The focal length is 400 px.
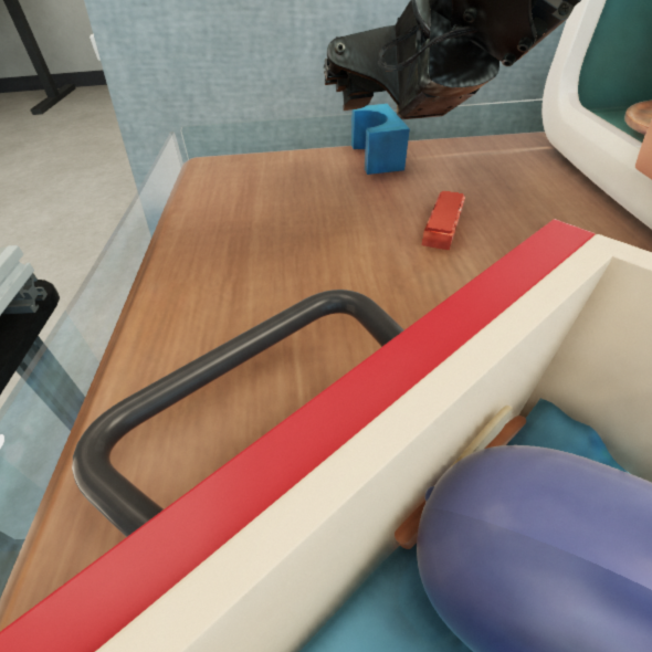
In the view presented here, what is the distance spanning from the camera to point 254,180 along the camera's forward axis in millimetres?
300

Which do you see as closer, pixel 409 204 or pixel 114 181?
pixel 409 204

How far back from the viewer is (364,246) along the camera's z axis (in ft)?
0.76

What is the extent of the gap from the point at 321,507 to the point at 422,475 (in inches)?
1.12

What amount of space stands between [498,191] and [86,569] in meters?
0.30

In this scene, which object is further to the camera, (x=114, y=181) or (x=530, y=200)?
(x=114, y=181)

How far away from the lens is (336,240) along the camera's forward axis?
0.782 feet

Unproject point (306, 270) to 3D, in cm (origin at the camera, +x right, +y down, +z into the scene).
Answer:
(-1.1, -3.0, 21.8)

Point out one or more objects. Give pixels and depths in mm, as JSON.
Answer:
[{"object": "blue toy", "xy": [381, 126], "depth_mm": 287}, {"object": "red toy brick", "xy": [451, 206], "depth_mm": 240}]

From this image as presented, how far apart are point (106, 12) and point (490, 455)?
41.2cm

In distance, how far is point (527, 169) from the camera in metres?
0.30

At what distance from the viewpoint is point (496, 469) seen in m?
0.06

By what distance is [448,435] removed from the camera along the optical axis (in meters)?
0.06

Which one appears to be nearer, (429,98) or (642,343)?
(642,343)

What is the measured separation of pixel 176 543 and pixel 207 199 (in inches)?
10.73

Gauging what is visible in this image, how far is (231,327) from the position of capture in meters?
0.19

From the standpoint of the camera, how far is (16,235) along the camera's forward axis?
154.6 centimetres

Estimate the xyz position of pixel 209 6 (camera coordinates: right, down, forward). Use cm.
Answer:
(-9.3, -25.3, 31.7)
